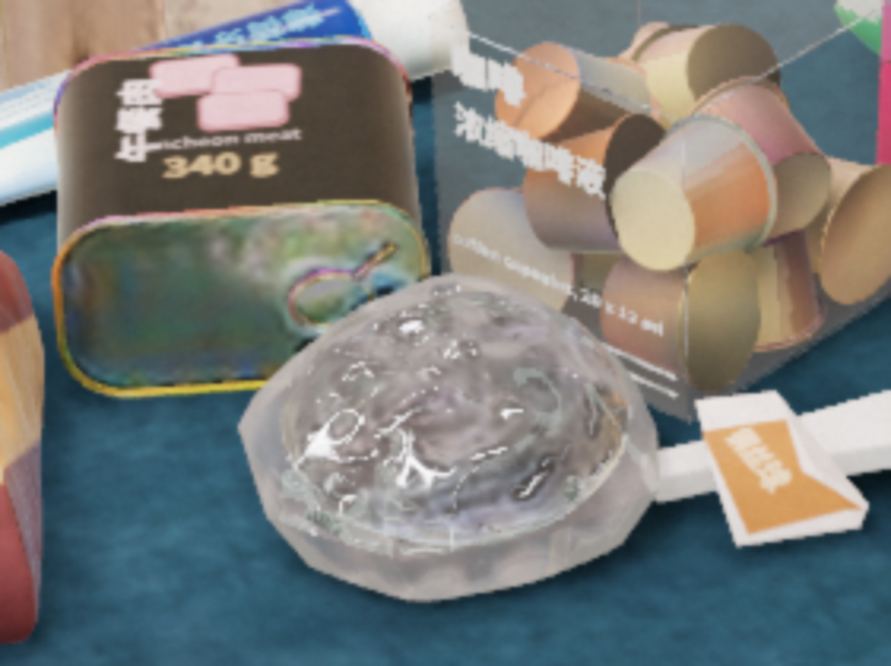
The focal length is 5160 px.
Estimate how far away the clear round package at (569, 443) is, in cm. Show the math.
Physical size ≈ 6.3 cm
Opposite edges: (546, 305), (589, 558)
Apparent size = √((589 − 546)² + (558 − 305)²) = 257 px
Distance from the camera = focal length × physical size ÷ apparent size = 5160 × 6.3 ÷ 257 = 126.5 cm
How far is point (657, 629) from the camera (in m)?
1.183
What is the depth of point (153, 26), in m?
2.057
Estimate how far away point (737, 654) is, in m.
1.172
